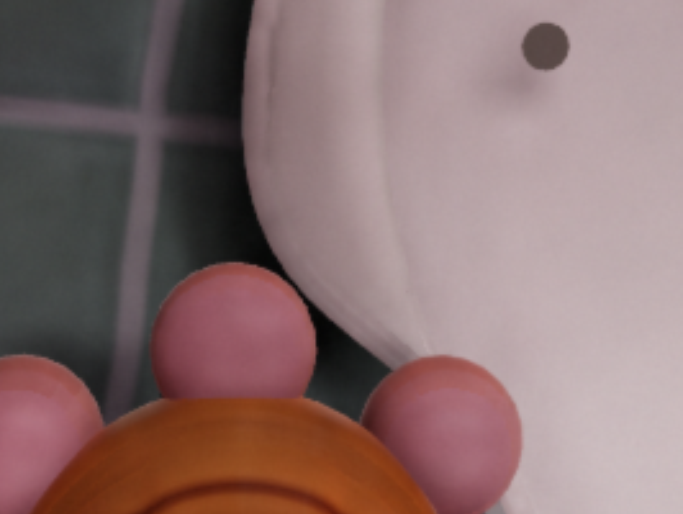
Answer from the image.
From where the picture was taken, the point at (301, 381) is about 141 millimeters away.
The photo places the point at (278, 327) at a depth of 138 millimeters.
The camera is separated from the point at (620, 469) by 183 millimeters.
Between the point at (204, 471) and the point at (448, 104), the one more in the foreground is the point at (204, 471).
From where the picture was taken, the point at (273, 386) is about 139 millimeters away.
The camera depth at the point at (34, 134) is 170 millimeters.
